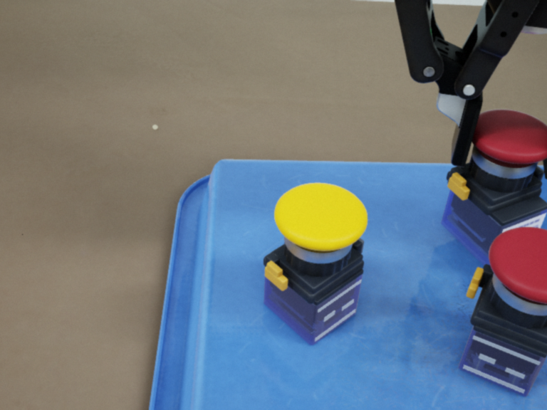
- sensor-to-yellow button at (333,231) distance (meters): 0.282
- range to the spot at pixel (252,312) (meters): 0.334
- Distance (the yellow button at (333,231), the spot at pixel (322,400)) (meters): 0.076
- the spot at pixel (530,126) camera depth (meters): 0.327
